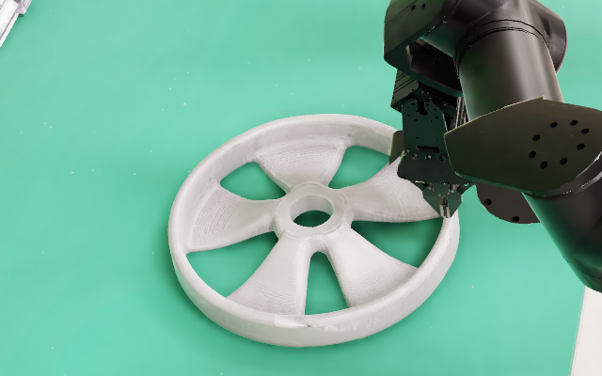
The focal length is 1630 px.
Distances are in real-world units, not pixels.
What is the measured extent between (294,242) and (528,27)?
0.416 m

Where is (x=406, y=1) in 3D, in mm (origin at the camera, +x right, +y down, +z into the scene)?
(87, -153, 1336)

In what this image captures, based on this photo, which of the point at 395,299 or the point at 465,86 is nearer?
the point at 465,86

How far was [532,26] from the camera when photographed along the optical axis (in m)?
1.297

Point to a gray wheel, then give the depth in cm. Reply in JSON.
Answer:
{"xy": [392, 282], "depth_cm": 160.2}

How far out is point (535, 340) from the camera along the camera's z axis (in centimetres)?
154.8

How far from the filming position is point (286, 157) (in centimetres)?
174.1

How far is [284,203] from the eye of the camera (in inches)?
65.09

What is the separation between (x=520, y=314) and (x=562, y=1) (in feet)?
1.560

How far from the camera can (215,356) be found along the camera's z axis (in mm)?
1573

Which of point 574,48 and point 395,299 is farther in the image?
point 574,48

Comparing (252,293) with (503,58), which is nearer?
(503,58)

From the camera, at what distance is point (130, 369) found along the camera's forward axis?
1.572 metres

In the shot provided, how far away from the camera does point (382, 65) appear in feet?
6.053

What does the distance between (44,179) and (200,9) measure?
1.029 feet

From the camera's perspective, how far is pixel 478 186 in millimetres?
1200

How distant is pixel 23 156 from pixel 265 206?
0.308 m

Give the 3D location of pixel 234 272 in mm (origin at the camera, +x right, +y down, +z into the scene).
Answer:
(-67, 85, 1647)
